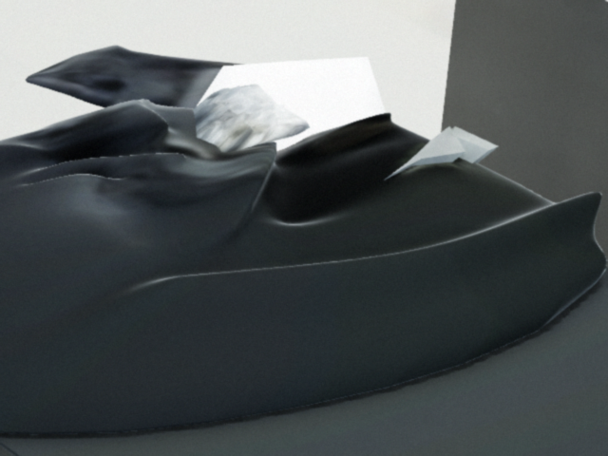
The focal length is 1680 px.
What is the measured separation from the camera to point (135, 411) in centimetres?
78.0

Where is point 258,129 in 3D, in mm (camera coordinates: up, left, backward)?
(52, 24, -886)

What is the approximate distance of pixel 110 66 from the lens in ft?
3.121

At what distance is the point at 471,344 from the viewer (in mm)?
813

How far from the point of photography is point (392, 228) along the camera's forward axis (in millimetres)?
840

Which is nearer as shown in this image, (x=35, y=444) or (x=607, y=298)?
(x=35, y=444)

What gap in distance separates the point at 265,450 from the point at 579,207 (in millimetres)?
204

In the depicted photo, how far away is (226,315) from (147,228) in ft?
0.230

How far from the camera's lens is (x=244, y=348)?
792mm

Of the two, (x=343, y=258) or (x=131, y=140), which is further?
(x=131, y=140)

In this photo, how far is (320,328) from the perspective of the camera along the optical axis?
2.623 feet

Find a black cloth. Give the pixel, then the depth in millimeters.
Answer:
(368, 284), 807 millimeters

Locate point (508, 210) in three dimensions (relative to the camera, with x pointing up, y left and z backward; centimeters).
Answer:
(0.9, -10.4, -85.5)

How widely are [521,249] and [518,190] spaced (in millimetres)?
50

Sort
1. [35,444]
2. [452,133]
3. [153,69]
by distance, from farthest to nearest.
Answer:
[153,69] → [452,133] → [35,444]

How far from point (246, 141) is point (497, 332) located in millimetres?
171

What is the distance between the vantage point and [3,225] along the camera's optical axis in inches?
32.83

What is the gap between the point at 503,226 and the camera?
0.829 meters
